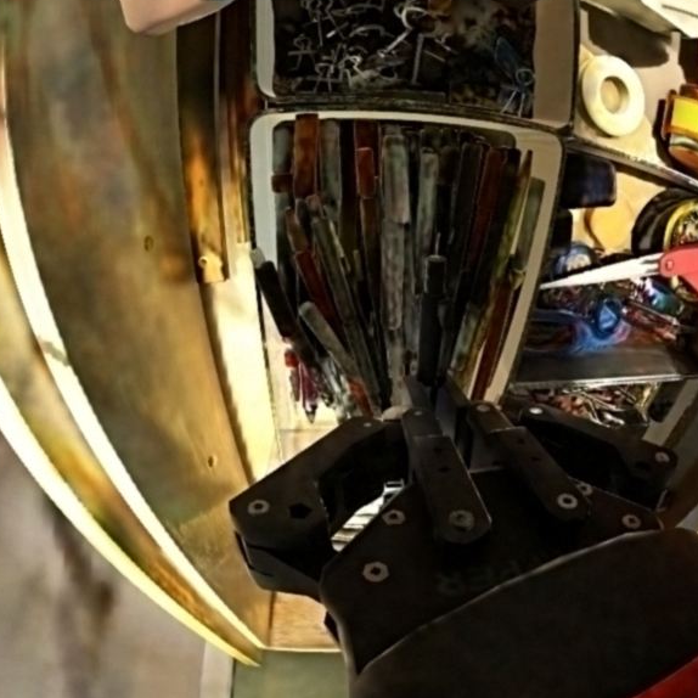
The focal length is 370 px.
Identify the one closer to the camera: the black pen at 435,330 or the surface at 614,432. Reply in plain English.
Answer: the surface at 614,432
For this image, determine the depth of the loose pen at 389,286. In m, please. Reply in plain English.
Answer: Around 0.188 metres.
What is the distance between the camera and the surface at 538,444, in m? Reply in plain English.
Answer: I'd say 0.090 metres.
How much is the distance from the black pen at 435,330 to the loose pen at 389,286, in m? Reply in plain English.
Answer: It comes to 0.057 metres.
Depth-wise, the surface at 179,258 or the surface at 443,417: which comes first? Reply in plain English.
Answer: Pretty sure it's the surface at 443,417.
Need depth of the surface at 41,505 from the camera. In m, please. Reply in plain English.
Answer: The depth is 0.535 metres.
How far is the surface at 156,595 located from the surface at 443,417, in m? Reply in plain English.
Answer: Roughly 0.204 metres in a straight line.
